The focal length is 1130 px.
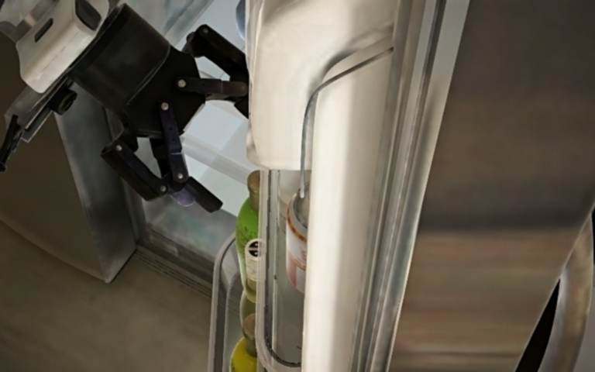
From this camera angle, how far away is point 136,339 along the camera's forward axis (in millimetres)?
2182

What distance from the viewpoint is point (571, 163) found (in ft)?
1.884

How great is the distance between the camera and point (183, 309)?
2216mm

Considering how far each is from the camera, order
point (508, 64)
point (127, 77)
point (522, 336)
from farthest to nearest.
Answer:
point (127, 77) → point (522, 336) → point (508, 64)

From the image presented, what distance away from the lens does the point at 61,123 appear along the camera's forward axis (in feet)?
5.669

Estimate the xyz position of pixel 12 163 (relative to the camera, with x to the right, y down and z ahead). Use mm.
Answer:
(-494, -38, 1953)

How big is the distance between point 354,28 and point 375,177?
11.5cm

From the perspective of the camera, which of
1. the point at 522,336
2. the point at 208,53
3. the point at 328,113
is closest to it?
the point at 328,113

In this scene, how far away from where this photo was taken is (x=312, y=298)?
0.788m

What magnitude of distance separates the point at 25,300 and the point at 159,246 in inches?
11.27

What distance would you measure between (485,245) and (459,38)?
19.4cm

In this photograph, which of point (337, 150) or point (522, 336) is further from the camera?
point (522, 336)

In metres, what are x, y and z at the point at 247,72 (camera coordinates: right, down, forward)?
(-0.042, -0.096, 0.950)

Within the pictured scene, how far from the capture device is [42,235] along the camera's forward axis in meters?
2.158

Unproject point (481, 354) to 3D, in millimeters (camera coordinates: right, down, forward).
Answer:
(128, 117, 785)

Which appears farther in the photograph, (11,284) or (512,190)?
(11,284)

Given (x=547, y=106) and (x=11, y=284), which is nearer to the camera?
(x=547, y=106)

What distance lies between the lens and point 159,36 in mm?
903

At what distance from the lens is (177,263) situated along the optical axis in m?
2.187

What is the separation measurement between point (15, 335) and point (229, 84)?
4.533ft

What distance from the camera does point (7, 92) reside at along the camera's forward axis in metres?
1.732

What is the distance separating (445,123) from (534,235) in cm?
12.6

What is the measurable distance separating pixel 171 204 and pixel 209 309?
0.730 feet
